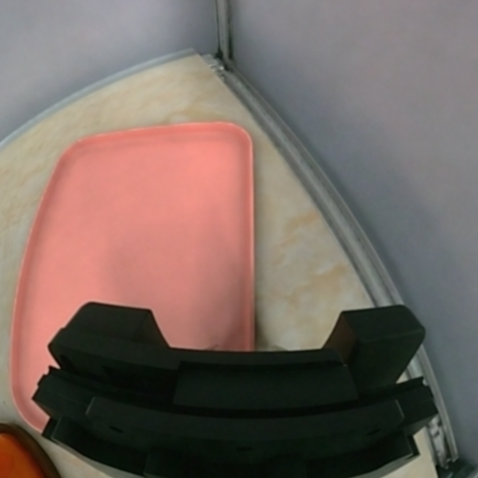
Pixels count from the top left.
Checking the surface at (227,161) against the surface at (409,17), the one nearer my gripper is the surface at (227,161).
Relative to the end effector, the surface at (458,190) falls on the right.
